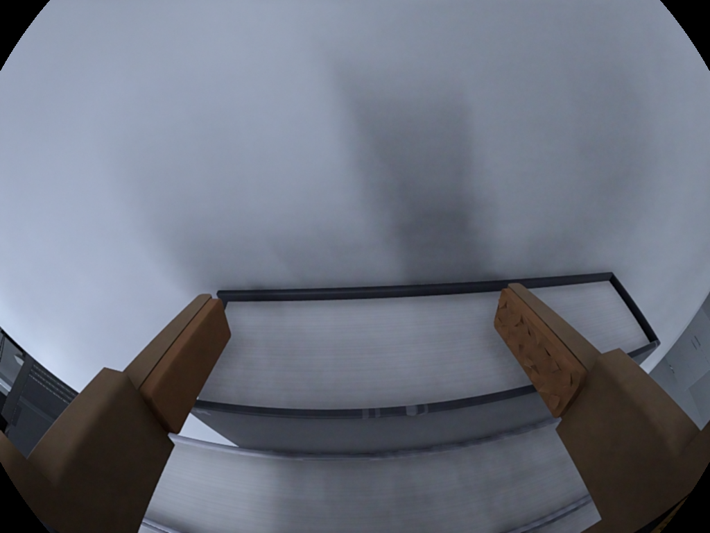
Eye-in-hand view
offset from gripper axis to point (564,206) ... 67 mm right, then 28 mm up
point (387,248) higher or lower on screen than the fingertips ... higher
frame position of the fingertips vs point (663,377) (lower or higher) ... higher
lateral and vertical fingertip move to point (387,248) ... 8 mm right, then 11 mm up
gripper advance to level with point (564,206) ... 14 mm
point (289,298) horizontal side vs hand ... left
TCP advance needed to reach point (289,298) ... 21 mm
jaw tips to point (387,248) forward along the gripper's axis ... 19 mm
